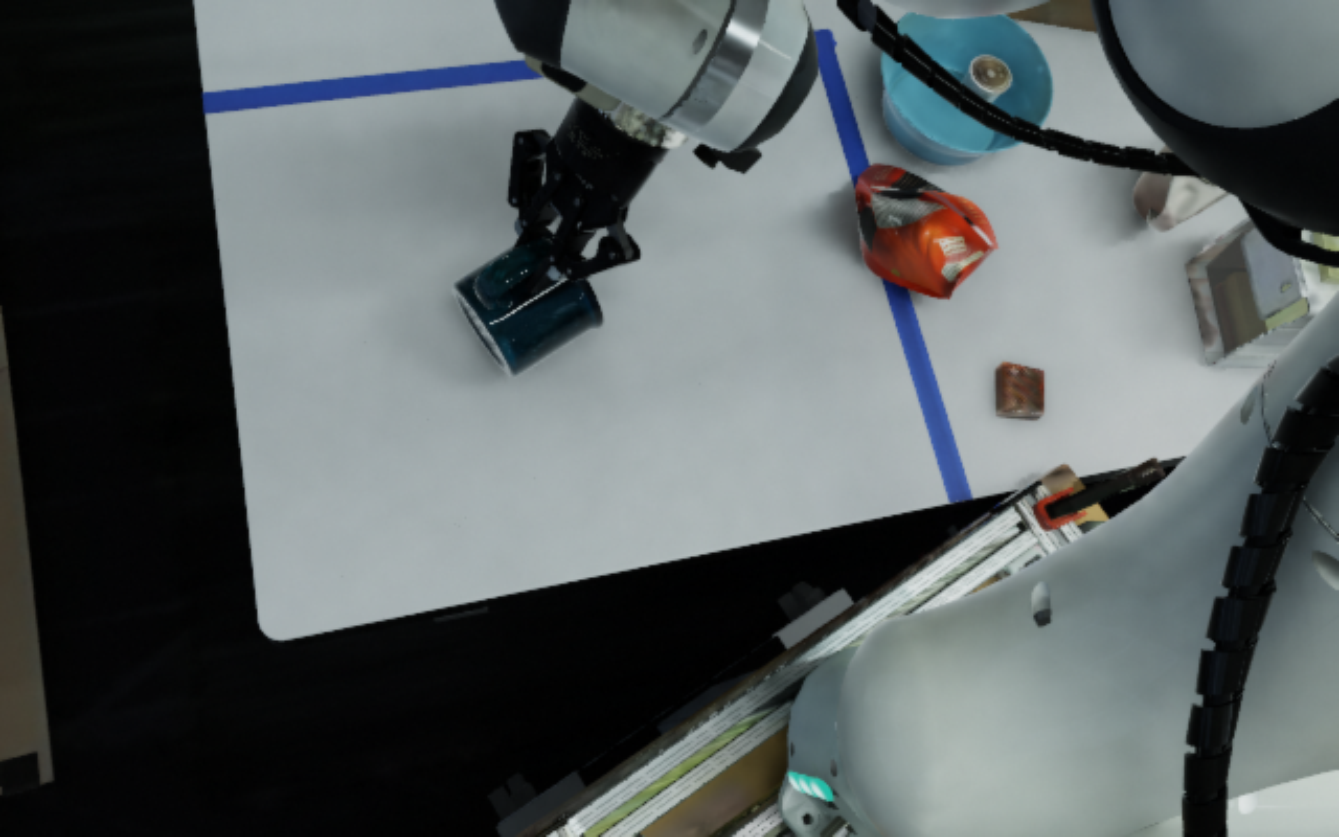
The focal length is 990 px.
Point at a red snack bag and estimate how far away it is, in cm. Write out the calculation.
Position in the image: (902, 222)
Opposite edges: (855, 206), (980, 265)
Span in the image = √((980 - 855)² + (265 - 206)²) = 138 px
True span ≈ 13.0 cm
Depth = focal length · true span / span in the image = 990 · 13.0 / 138 = 93.3 cm
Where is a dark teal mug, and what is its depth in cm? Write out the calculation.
Position in the image: (496, 287)
Opposite edges: (499, 253), (557, 351)
Span in the image = √((557 - 499)² + (351 - 253)²) = 114 px
True span ≈ 9.4 cm
Depth = focal length · true span / span in the image = 990 · 9.4 / 114 = 81.6 cm
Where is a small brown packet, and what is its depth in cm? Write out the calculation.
Position in the image: (1022, 390)
Opposite edges: (1018, 364), (1018, 417)
Span in the image = 417 - 364 = 53 px
True span ≈ 5.3 cm
Depth = focal length · true span / span in the image = 990 · 5.3 / 53 = 99.0 cm
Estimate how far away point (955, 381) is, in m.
0.948
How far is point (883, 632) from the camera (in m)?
0.418
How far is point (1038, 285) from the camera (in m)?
0.994
